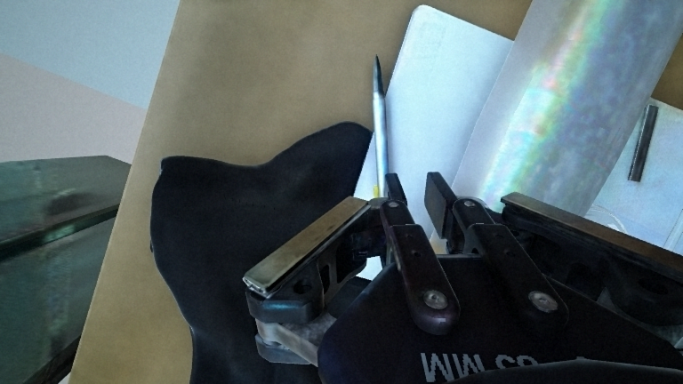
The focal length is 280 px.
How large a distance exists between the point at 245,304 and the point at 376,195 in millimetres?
119

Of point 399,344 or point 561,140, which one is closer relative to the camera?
point 399,344

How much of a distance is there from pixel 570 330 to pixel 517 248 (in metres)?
0.025

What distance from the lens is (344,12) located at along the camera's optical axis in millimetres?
203

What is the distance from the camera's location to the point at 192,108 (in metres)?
0.204

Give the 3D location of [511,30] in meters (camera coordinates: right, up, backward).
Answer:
(0.130, 0.123, -0.218)

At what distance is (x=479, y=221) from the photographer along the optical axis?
0.109 meters

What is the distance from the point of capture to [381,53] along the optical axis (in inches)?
8.30

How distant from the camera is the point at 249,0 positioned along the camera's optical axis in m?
0.196

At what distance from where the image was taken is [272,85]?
0.207m

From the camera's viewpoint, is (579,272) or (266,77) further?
(266,77)

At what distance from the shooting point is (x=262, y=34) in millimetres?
200

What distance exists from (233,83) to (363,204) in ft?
0.483

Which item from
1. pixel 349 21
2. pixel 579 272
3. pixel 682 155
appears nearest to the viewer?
pixel 579 272

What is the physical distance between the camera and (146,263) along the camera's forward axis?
0.221 metres

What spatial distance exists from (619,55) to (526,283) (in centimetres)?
15.1

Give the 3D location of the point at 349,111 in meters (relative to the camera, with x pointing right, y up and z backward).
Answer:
(0.006, 0.061, -0.216)
